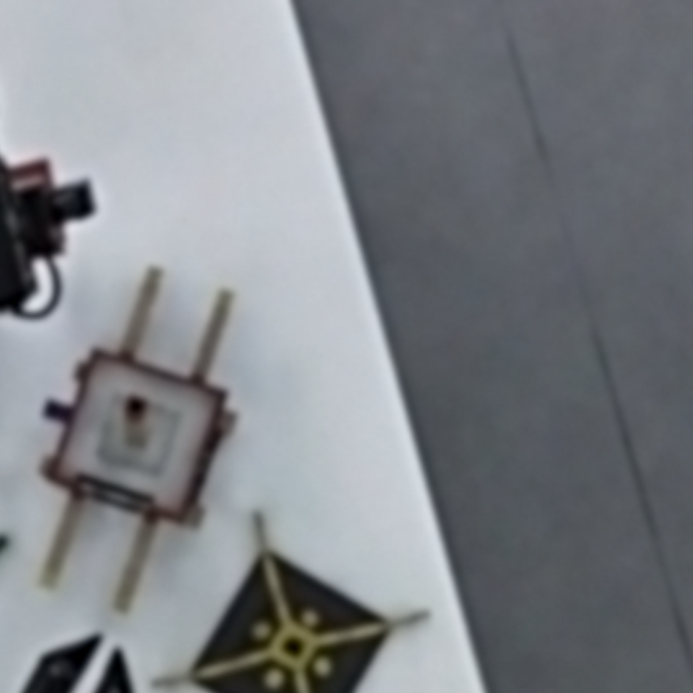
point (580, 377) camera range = 2.9 m.
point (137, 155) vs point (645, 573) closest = Point (137, 155).
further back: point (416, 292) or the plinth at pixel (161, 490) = Point (416, 292).
